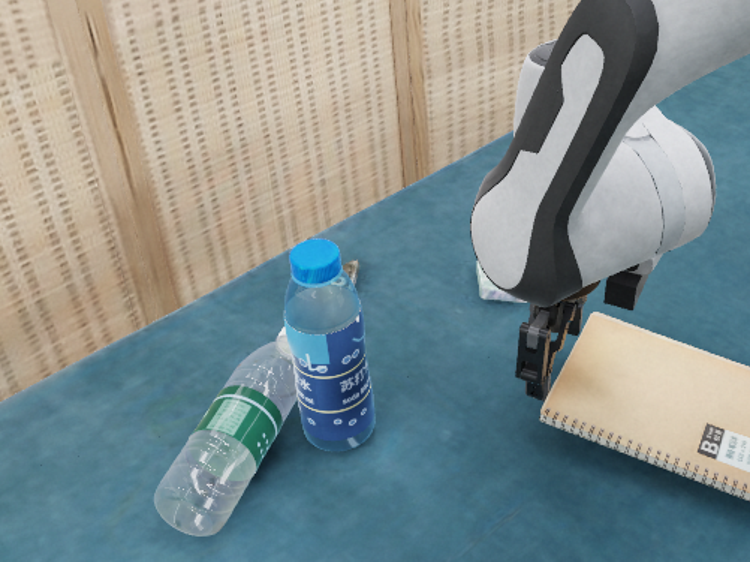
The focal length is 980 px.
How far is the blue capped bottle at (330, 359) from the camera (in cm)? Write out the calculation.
Actual span ≈ 6.4 cm
Endpoints: (293, 366), (366, 354)
Span in pixels = √((366 - 293)² + (366 - 354)²) = 74 px
Depth = focal length · actual span / span in pixels = 980 · 6.4 / 74 = 84.8 cm
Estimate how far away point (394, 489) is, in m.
0.88
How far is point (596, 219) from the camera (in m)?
0.65
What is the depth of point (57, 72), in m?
1.14
